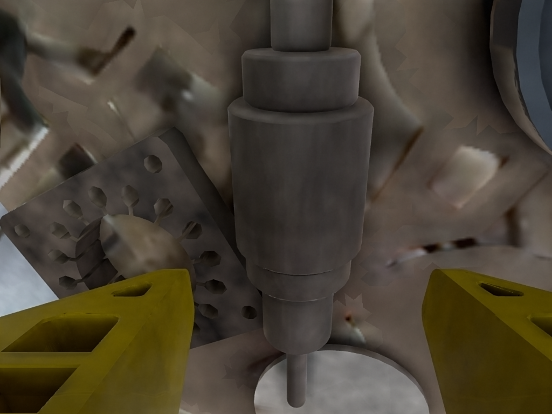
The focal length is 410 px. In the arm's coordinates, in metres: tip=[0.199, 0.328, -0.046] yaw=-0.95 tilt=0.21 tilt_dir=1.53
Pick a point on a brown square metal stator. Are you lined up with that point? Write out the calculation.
Brown square metal stator: at (157, 170)
Where the gripper would land: (314, 252)
Offset right in the image ≈ -0.048 m
Offset up in the image ≈ 0.011 m
Image right, in the arm's axes = (cos(yaw), sin(yaw)) = (cos(-0.95), sin(-0.95)) = (0.582, -0.813)
Image up, in the arm's axes = (-sin(yaw), cos(yaw)) = (0.813, 0.582)
Move = offset right · image right + offset up · image up = -0.048 · (0.582, -0.813) + 0.011 · (0.813, 0.582) = (-0.019, 0.045) m
New position = tip + move = (0.199, 0.328) + (-0.019, 0.045) = (0.180, 0.373) m
Distance to move = √((-0.019)² + 0.045²) = 0.049 m
Lined up (within 0.02 m)? 0.049 ≥ 0.02, so no
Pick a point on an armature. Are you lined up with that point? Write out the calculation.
Armature: at (285, 88)
Where the gripper would land: (314, 252)
Offset right in the image ≈ -0.008 m
Offset up in the image ≈ 0.038 m
Image right, in the arm's axes = (cos(yaw), sin(yaw)) = (cos(-0.95), sin(-0.95)) = (0.582, -0.813)
Image up, in the arm's axes = (-sin(yaw), cos(yaw)) = (0.813, 0.582)
Move = offset right · image right + offset up · image up = -0.008 · (0.582, -0.813) + 0.038 · (0.813, 0.582) = (0.026, 0.029) m
New position = tip + move = (0.199, 0.328) + (0.026, 0.029) = (0.225, 0.357) m
Distance to move = √(0.026² + 0.029²) = 0.039 m
Lined up (within 0.02 m)? 0.039 ≥ 0.02, so no
